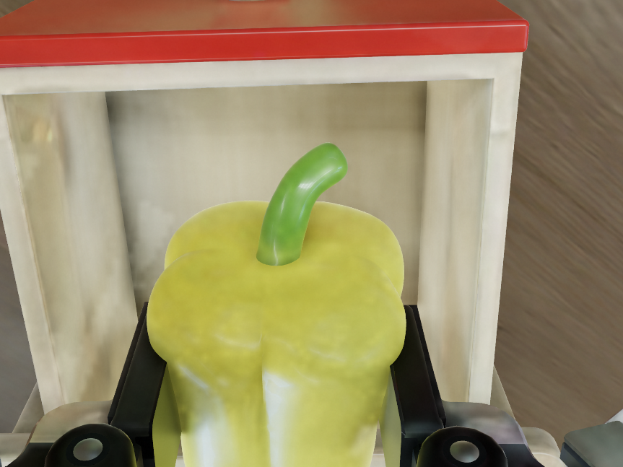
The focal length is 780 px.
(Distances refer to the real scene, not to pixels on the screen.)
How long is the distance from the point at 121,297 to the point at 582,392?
7.44 inches

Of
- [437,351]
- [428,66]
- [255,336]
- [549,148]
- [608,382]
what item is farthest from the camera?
[608,382]

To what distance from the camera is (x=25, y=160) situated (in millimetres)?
173

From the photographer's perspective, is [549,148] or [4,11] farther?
[549,148]

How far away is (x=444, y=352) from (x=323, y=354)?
11.5cm

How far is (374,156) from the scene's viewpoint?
0.256 m

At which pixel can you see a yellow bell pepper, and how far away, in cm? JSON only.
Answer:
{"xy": [307, 322], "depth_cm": 12.3}

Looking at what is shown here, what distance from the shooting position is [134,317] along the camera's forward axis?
0.278m

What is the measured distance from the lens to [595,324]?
0.305 meters

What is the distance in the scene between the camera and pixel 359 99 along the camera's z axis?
0.247 meters

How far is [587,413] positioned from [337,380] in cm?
23.4

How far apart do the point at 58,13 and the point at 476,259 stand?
0.113m

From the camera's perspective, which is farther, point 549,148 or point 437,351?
point 549,148

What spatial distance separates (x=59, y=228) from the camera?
19.5 cm

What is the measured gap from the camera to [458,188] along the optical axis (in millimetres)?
200

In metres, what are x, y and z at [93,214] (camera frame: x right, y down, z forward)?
(-0.064, -0.006, 0.227)

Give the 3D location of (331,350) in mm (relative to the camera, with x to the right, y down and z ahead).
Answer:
(3, 18, 122)

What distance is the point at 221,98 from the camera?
0.246 m
